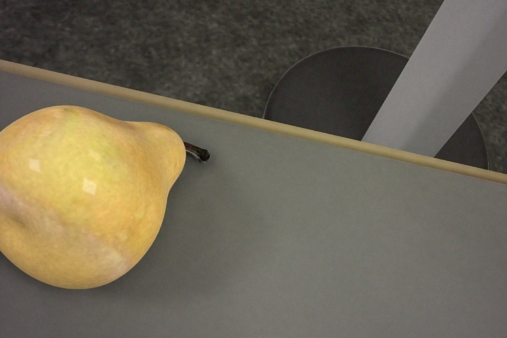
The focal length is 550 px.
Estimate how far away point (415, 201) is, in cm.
29.1
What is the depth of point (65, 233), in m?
0.183
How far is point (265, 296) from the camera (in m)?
0.248
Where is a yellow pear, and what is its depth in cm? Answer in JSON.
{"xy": [87, 229], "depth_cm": 18.4}
